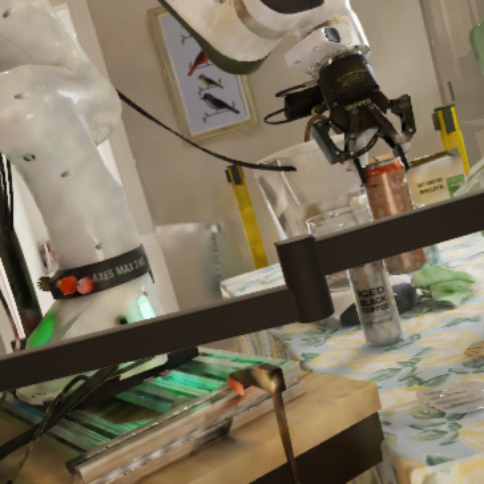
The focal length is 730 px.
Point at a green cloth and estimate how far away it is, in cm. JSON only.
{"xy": [444, 290], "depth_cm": 120.2}
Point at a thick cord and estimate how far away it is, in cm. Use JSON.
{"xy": [24, 440], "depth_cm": 82.1}
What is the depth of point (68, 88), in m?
0.852
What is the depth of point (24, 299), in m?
0.953
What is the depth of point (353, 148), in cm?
99.4
